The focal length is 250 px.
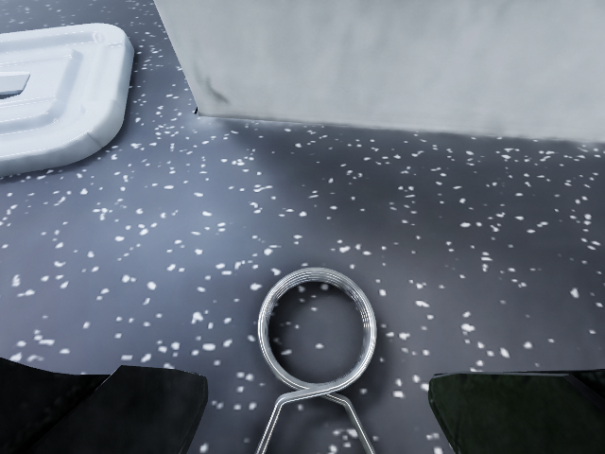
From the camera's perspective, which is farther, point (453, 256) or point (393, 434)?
point (453, 256)

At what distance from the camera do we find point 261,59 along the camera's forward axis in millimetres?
177

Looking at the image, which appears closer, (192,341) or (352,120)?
(192,341)

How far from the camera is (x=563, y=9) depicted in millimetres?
137

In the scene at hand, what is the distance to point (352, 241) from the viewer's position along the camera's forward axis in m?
0.16

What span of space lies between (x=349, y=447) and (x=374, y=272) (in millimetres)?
85

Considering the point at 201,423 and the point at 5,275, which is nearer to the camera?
the point at 201,423

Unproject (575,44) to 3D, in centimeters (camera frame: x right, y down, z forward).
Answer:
(16.5, -11.0, 15.0)

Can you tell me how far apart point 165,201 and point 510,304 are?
22.8 cm

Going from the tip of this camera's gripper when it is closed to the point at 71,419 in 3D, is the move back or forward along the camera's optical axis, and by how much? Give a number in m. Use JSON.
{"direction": "back", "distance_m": 0.054}

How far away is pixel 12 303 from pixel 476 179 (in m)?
0.31

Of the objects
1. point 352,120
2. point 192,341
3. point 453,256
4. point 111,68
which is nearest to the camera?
point 192,341

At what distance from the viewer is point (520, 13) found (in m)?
0.14

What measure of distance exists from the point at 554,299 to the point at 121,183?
0.962 ft

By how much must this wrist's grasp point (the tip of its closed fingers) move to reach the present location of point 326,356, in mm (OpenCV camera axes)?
(8, 12, 34)

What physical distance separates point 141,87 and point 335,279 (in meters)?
0.26

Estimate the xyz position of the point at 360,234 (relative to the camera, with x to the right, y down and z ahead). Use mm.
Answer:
(38, 5, 163)

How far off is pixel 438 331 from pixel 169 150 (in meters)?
0.23

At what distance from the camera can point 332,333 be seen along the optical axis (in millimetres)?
134

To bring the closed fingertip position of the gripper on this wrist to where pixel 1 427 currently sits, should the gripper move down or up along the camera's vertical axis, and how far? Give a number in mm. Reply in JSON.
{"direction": "up", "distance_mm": 28}

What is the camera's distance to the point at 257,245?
16.0cm

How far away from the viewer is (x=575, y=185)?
0.18 m

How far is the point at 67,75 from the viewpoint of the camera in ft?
0.76

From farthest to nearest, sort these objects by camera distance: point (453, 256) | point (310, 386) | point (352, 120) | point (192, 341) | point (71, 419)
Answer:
point (352, 120) > point (453, 256) > point (192, 341) > point (310, 386) > point (71, 419)

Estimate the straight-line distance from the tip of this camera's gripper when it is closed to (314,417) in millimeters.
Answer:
41

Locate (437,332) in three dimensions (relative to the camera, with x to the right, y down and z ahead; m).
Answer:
(0.073, 0.057, 0.134)

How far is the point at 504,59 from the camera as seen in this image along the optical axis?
0.526 ft
